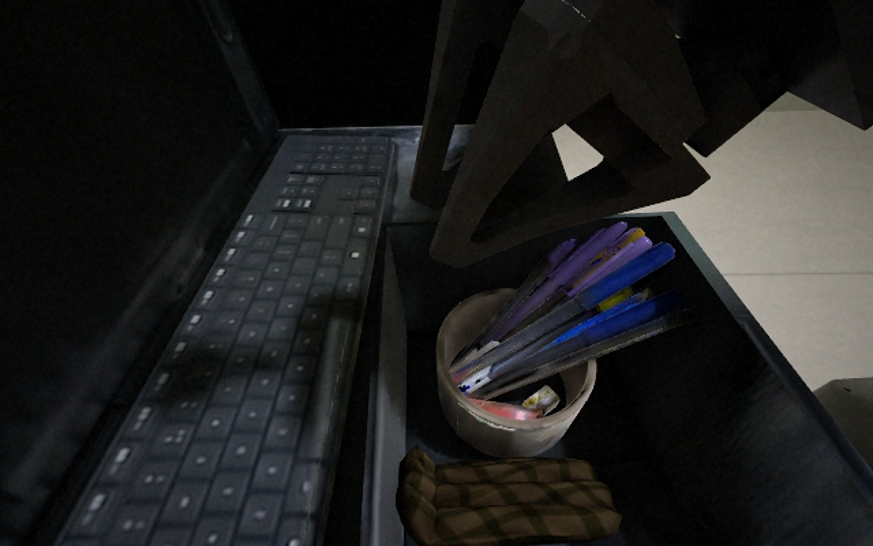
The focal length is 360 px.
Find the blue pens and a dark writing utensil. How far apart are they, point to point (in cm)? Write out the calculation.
Blue pens: at (667, 307), depth ≈ 17.8 cm
Dark writing utensil: at (626, 340), depth ≈ 18.1 cm
Gap across the image ≈ 2.5 cm
Depth gap = 18.1 − 17.8 = 0.3 cm
Straight-line distance = √(gap across the image² + depth gap²) = √(2.5² + 0.3²) = 2.5 cm
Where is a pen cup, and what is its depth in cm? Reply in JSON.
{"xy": [580, 381], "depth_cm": 20.1}
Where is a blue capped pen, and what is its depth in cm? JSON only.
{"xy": [600, 294], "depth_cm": 18.6}
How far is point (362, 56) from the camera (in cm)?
42.9
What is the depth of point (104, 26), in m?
0.228
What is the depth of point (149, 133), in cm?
26.2
